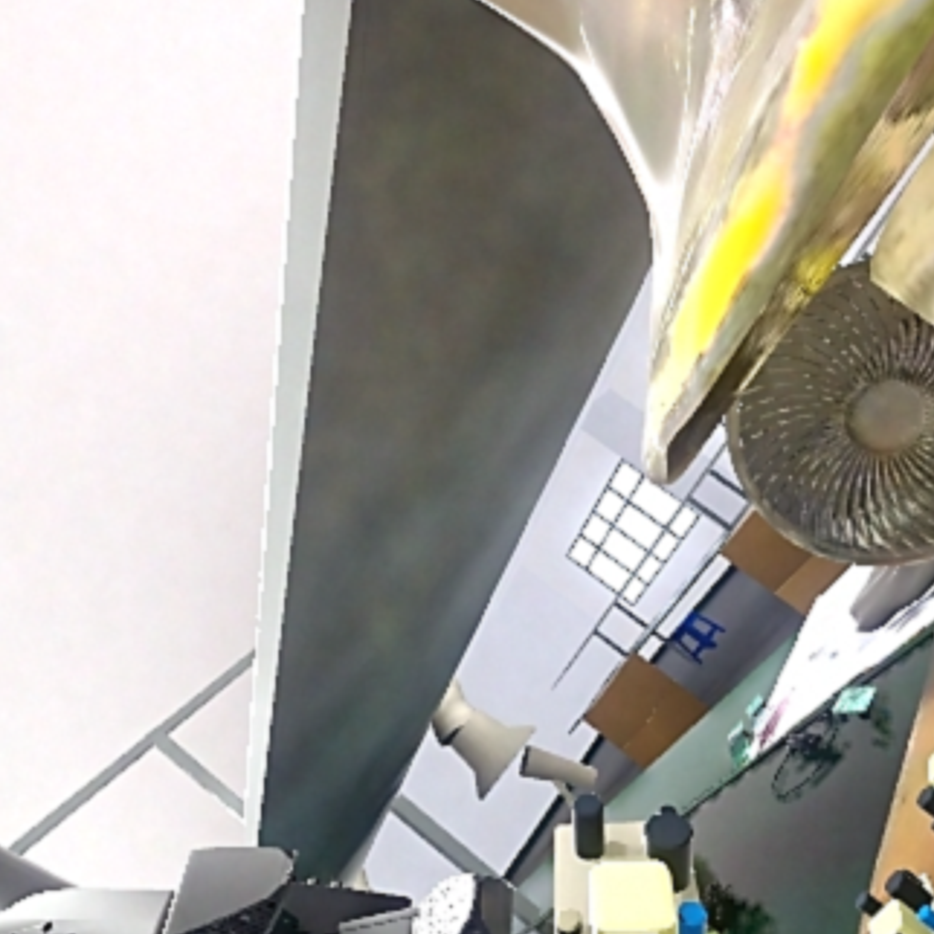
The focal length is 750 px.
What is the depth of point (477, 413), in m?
0.591
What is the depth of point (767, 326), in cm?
22.5
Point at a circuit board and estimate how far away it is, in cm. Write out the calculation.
Pixel: (604, 932)
Endpoints: (554, 926), (704, 926)
Size in pixels = 704 - 554 = 150 px
Actual size ≈ 3.3 cm
Distance from the camera = focal length × actual size / size in pixels = 750 × 3.3 / 150 = 16.5 cm
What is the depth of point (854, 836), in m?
0.630
